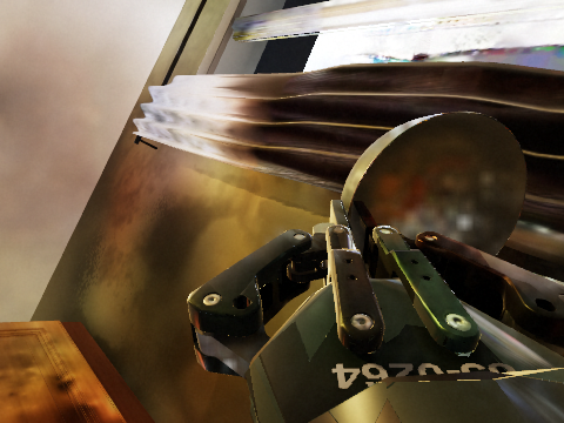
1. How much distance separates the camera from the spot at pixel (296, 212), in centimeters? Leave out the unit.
68.2
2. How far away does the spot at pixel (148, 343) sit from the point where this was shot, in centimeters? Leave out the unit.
83.8
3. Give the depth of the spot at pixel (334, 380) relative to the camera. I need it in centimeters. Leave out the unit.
6.3
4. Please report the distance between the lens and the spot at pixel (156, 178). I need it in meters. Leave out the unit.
1.072
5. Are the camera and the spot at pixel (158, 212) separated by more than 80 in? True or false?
False.
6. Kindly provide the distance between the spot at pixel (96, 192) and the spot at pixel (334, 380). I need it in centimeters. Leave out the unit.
150.4
